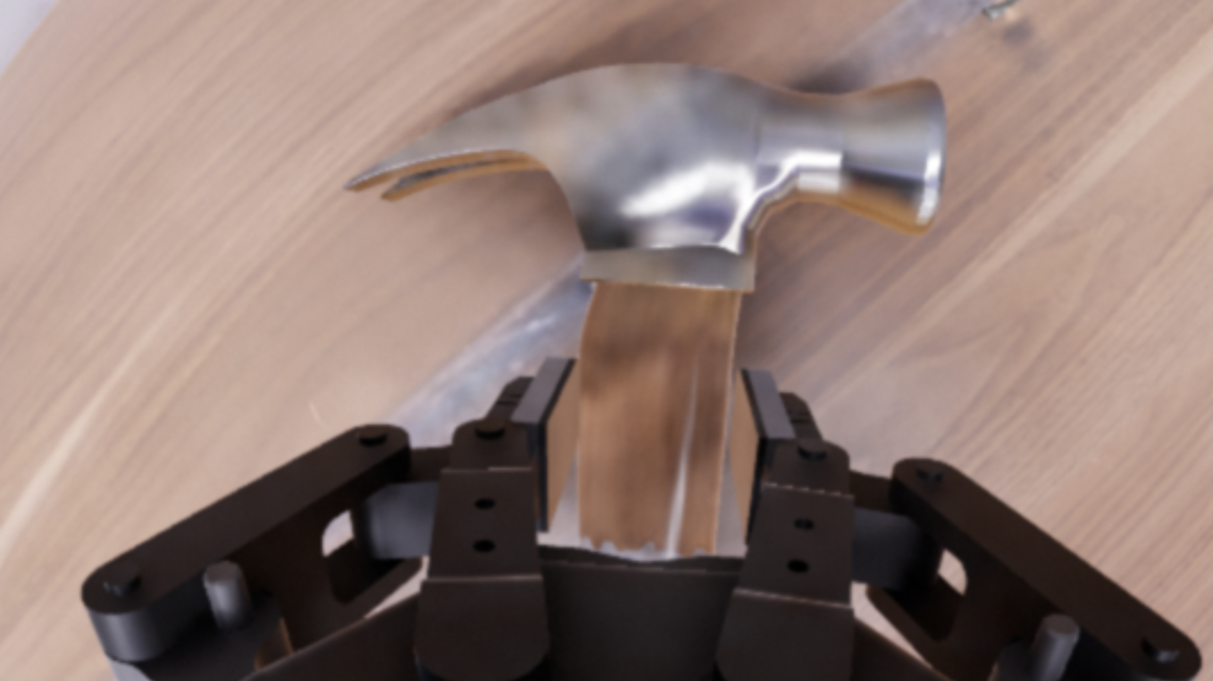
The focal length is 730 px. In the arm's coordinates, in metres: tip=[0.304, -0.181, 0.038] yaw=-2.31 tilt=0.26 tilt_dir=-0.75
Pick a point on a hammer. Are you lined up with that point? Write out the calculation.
Hammer: pixel (743, 148)
Going straight down, the gripper lands at: (655, 404)
Offset right in the image ≈ 0.017 m
Offset up in the image ≈ 0.060 m
Image right, in the arm's axes = (cos(yaw), sin(yaw)) = (cos(-2.31), sin(-2.31)) = (-0.674, -0.739)
Image up, in the arm's axes = (-sin(yaw), cos(yaw)) = (0.739, -0.674)
Move = offset right × image right + offset up × image up = 0.017 × (-0.674, -0.739) + 0.060 × (0.739, -0.674) = (0.033, -0.053) m
Goal = tip + move = (0.304, -0.181) + (0.033, -0.053) = (0.337, -0.234) m
Distance to move = √(0.033² + (-0.053)²) = 0.062 m
Lined up (within 0.02 m)? 0.062 ≥ 0.02, so no
